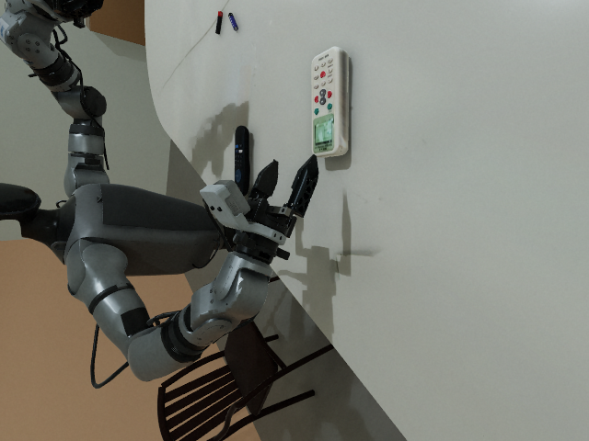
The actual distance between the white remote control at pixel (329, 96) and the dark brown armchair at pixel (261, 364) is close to 51.1 inches.
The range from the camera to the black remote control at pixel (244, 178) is 22.0 inches.
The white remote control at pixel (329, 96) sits 14.0 inches from the camera.
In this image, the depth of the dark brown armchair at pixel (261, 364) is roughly 52.5 inches.
